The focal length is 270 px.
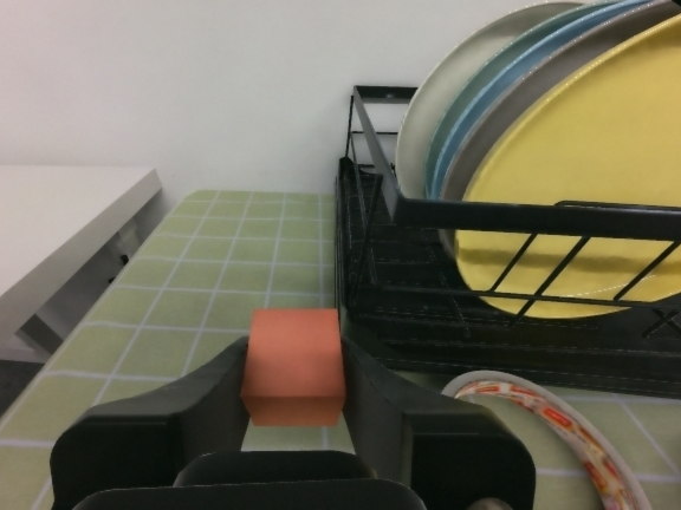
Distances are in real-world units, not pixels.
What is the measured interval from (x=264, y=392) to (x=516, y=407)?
17.3 cm

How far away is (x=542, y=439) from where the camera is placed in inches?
6.88

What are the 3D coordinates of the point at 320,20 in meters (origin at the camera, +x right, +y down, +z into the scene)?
(-0.028, -0.257, 0.292)

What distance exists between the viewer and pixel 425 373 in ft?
0.622

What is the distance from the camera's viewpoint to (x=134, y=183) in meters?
0.333

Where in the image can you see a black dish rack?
(419, 327)

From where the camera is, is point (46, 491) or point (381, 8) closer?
point (46, 491)

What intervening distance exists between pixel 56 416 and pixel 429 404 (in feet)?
0.706

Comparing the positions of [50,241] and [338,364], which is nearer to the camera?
[338,364]

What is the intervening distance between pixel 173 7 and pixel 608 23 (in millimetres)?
372

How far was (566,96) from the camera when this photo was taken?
6.07 inches

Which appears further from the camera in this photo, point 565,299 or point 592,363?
point 592,363

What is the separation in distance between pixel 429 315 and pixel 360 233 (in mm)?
113

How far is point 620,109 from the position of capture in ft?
0.527

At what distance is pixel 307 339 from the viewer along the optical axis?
101mm

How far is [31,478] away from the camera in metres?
0.114

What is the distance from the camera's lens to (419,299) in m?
0.231

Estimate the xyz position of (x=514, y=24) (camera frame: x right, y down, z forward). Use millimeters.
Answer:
(125, -175, 225)
